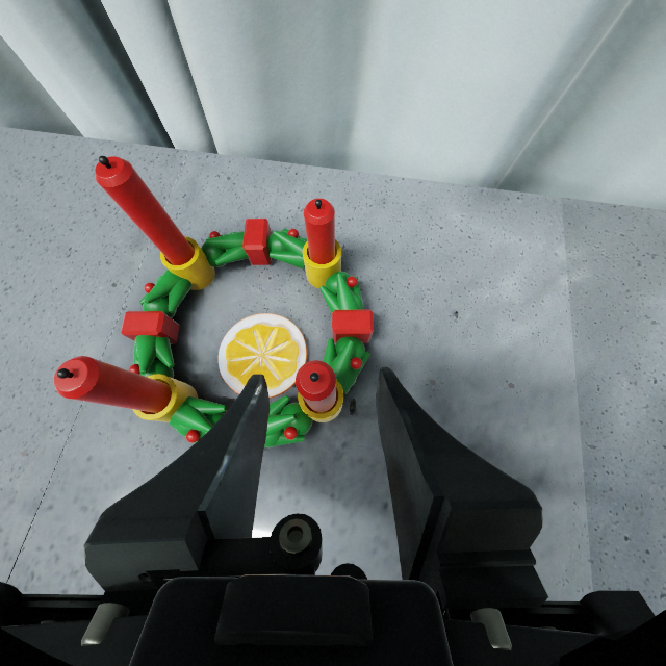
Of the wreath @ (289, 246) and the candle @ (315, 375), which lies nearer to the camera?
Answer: the candle
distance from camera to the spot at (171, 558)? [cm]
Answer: 6.0 centimetres
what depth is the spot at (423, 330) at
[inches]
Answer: 8.1 inches
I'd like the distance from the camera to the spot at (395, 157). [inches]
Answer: 11.6 inches
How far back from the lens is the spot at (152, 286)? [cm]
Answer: 19.5 centimetres
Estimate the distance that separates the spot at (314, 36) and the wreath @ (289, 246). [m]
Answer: 0.143 metres
